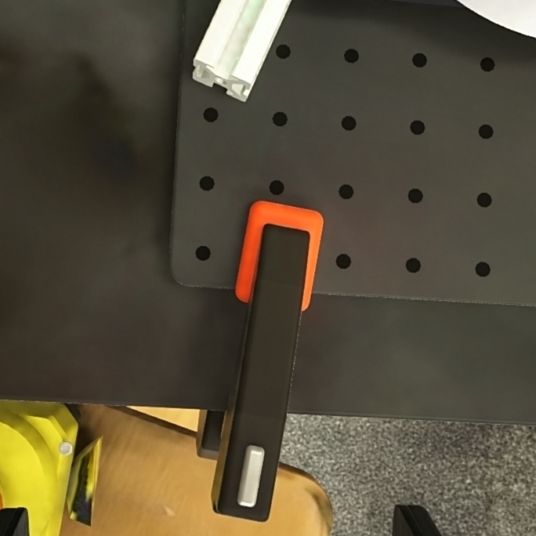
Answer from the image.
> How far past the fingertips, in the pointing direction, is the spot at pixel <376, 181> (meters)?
0.090 meters
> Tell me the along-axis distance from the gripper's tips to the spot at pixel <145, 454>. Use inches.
6.5 inches
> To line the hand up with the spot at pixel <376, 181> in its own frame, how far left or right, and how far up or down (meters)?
Right 0.062 meters, then up 0.071 meters
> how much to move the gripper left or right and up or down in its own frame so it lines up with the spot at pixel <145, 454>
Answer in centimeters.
Left 3.0 centimeters, then down 8.0 centimeters
